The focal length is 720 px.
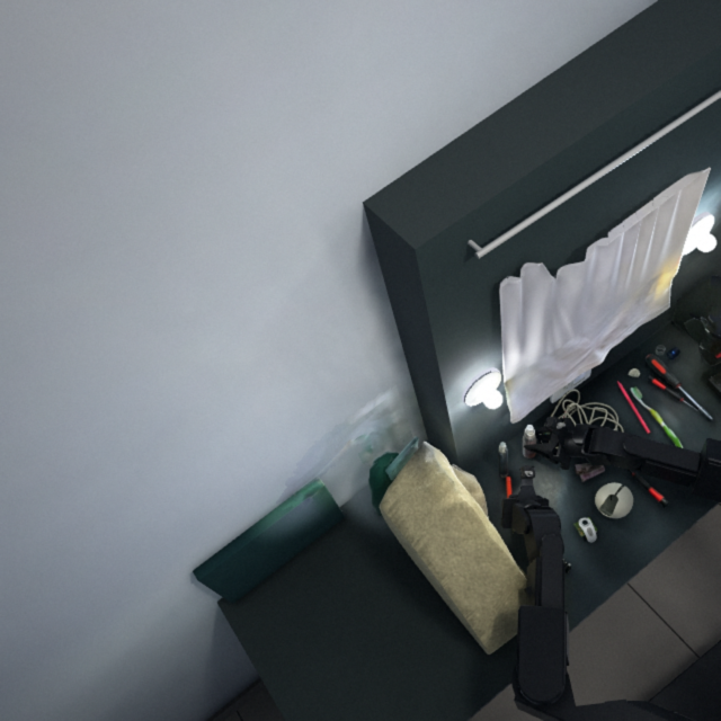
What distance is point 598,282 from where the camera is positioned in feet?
4.40

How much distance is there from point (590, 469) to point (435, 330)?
27.15 inches

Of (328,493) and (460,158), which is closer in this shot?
(460,158)

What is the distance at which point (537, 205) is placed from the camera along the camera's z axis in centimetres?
112.0

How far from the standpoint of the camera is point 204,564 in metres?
1.51

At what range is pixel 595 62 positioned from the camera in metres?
1.14

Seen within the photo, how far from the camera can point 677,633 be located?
2.12 meters

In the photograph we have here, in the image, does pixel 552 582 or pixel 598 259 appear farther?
pixel 552 582

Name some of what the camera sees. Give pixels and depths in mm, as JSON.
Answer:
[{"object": "large beige fuzzy block", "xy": [445, 549], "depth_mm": 1402}, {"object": "white hanging cloth", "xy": [580, 321], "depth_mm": 1419}, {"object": "white lamp", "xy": [484, 386], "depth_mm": 1429}, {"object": "white egg-shaped shell", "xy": [604, 499], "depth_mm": 1568}]

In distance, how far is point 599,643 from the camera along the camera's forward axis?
215.1 centimetres

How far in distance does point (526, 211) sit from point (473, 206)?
0.12 m

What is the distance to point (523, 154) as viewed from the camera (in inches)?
42.09

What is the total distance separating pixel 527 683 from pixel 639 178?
35.21 inches

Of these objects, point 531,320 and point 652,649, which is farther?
point 652,649

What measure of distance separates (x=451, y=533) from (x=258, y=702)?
4.043 feet

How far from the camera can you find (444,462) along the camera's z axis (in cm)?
146.1

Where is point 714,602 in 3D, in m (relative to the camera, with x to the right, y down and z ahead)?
(1.061, 0.723, 2.149)

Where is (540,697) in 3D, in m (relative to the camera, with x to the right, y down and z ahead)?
(0.306, 0.574, 1.222)
